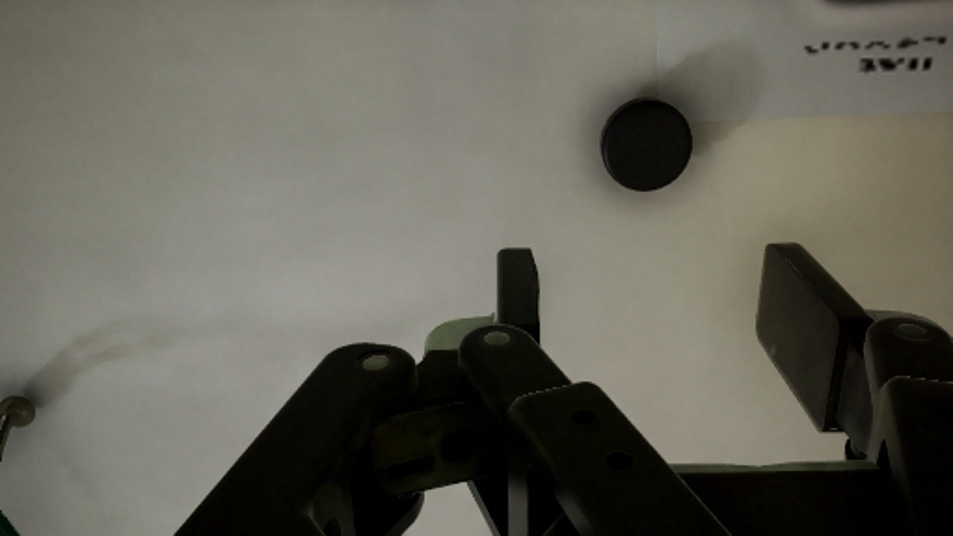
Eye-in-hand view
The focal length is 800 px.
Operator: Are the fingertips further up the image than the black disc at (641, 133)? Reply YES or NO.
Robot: NO
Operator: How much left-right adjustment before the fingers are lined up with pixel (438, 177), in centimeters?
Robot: left by 5
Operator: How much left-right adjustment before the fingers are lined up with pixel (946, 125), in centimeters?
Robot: right by 8
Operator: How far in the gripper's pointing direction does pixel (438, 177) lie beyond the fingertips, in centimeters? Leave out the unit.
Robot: 4
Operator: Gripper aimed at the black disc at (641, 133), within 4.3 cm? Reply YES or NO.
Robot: YES
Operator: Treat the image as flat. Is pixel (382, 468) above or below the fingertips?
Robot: below
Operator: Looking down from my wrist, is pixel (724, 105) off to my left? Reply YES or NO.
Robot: NO
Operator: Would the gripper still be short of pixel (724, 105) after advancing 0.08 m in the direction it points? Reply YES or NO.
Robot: NO
